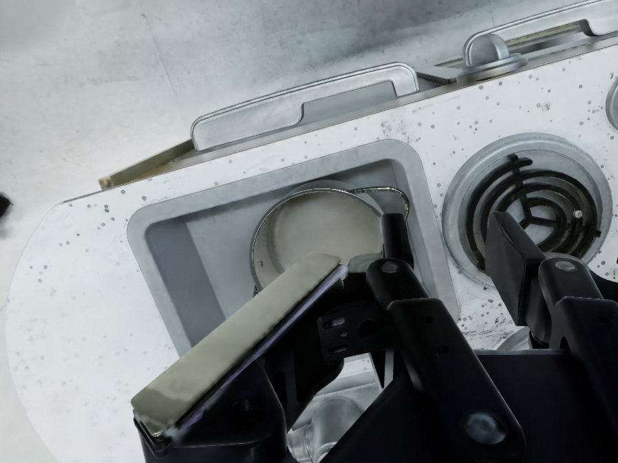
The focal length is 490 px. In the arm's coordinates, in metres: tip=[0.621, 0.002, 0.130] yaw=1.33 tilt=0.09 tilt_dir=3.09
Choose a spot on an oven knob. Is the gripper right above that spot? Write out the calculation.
Oven knob: pixel (489, 44)
Spot straight below the gripper: (398, 137)
Error right in the image: about 0.076 m
Error up in the image: about 0.070 m
Image right, in the arm's axes = (cos(yaw), sin(yaw)) = (cos(1.33), sin(1.33)) = (0.238, 0.971)
Image up, in the arm's axes = (-sin(yaw), cos(yaw)) = (-0.971, 0.238)
Move = error right * image right + error up * image up = 0.076 * (0.238, 0.971) + 0.070 * (-0.971, 0.238) = (-0.050, 0.090) m
New position = tip + move = (0.621, 0.002) + (-0.050, 0.090) = (0.571, 0.092) m
Length of the move = sqrt((-0.050)^2 + 0.090^2) = 0.103 m
Lined up (within 0.02 m)? 0.103 >= 0.02, so no
